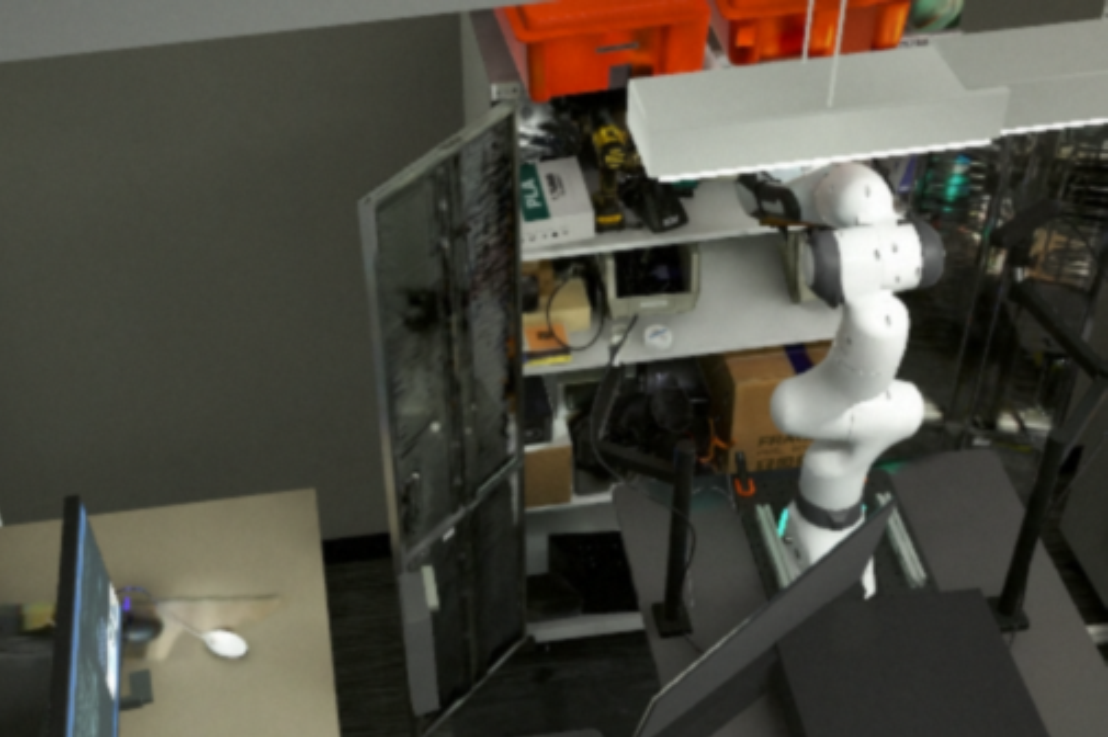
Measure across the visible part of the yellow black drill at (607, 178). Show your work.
Physical size: about 24.6 cm
Edges: (607, 114), (607, 231)
Apparent size = 231 - 114 = 117 px
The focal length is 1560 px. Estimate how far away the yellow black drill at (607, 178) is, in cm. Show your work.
Depth = focal length * physical size / apparent size = 1560 * 24.6 / 117 = 328.0 cm
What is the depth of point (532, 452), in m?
3.615
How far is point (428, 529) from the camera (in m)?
3.399
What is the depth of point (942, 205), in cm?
321.2
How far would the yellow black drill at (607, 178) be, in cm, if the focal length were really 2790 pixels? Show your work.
Depth = focal length * physical size / apparent size = 2790 * 24.6 / 117 = 586.6 cm
